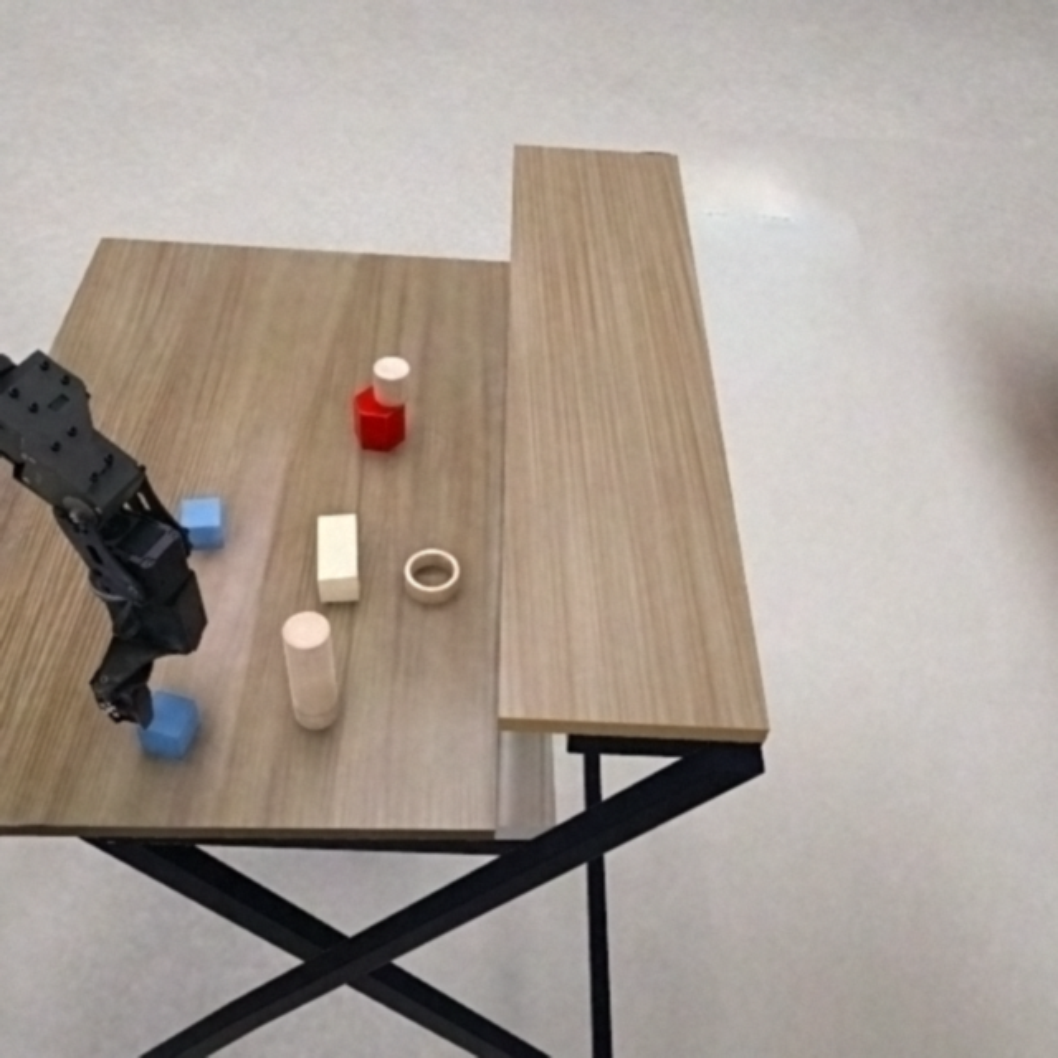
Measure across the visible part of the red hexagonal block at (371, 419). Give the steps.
Actual size ≈ 4.1 cm
Edge pixels: (353, 419), (405, 419)
Size in the image = 405 - 353 = 52 px
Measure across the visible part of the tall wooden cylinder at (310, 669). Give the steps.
Actual size ≈ 2.9 cm
Edge pixels: (287, 673), (333, 667)
Size in the image = sqrt((333 - 287)^2 + (673 - 667)^2) = 46 px
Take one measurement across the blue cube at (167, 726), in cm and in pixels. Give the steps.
Actual size ≈ 4.1 cm
Edge pixels: (154, 753), (182, 697)
Size in the image = sqrt((182 - 154)^2 + (753 - 697)^2) = 63 px
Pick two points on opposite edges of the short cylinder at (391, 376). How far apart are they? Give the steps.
Actual size ≈ 3.9 cm
Edge pixels: (391, 357), (391, 406)
Size in the image = 406 - 357 = 49 px
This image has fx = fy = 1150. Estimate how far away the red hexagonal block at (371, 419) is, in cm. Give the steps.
Distance from the camera = focal length * actual size / size in the image = 1150 * 4.1 / 52 = 90.7 cm
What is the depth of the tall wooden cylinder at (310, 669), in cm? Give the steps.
Distance from the camera = focal length * actual size / size in the image = 1150 * 2.9 / 46 = 72.5 cm
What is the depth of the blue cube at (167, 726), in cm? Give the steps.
Distance from the camera = focal length * actual size / size in the image = 1150 * 4.1 / 63 = 74.8 cm
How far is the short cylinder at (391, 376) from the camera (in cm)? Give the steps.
Distance from the camera = focal length * actual size / size in the image = 1150 * 3.9 / 49 = 91.5 cm
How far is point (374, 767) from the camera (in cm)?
74.7
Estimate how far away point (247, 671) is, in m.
0.792
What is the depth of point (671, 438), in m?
0.793
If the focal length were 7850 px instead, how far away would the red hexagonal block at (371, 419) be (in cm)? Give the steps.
Distance from the camera = focal length * actual size / size in the image = 7850 * 4.1 / 52 = 618.9 cm
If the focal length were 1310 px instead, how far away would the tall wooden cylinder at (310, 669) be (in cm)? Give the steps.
Distance from the camera = focal length * actual size / size in the image = 1310 * 2.9 / 46 = 82.6 cm
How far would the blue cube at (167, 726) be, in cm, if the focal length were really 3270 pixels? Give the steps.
Distance from the camera = focal length * actual size / size in the image = 3270 * 4.1 / 63 = 212.8 cm
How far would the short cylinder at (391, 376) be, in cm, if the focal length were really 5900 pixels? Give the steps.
Distance from the camera = focal length * actual size / size in the image = 5900 * 3.9 / 49 = 469.6 cm
